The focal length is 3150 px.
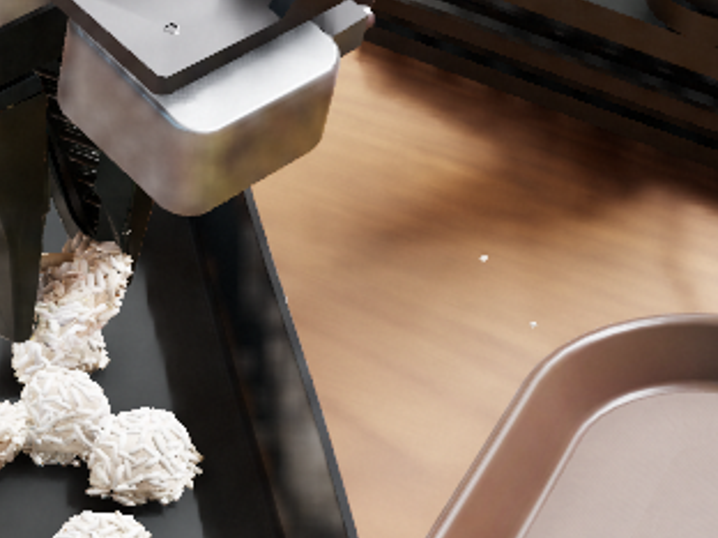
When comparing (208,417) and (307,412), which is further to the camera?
(208,417)

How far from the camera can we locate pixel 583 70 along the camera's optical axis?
36.70 inches

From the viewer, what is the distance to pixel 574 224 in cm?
89.3

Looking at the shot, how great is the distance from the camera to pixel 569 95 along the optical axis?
941 mm

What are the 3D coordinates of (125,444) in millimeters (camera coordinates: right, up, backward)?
(-57, -43, -770)

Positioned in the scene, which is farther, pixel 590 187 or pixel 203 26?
pixel 590 187

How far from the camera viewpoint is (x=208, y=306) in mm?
850

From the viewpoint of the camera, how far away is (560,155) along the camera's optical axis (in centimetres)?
92.5

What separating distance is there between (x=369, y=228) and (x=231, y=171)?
0.952 ft

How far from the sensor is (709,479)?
78.7 cm

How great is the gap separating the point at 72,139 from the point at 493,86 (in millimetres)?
279

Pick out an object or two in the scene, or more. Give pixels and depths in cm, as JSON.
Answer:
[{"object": "food scraps", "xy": [97, 270], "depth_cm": 69.6}]

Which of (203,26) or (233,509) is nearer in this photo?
(203,26)

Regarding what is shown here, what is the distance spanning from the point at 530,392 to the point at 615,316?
0.07 m

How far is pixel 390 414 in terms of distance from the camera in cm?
81.4

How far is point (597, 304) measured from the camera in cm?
85.8

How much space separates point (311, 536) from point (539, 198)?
0.20 metres

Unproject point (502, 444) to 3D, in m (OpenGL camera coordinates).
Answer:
(0.035, -0.043, -0.775)
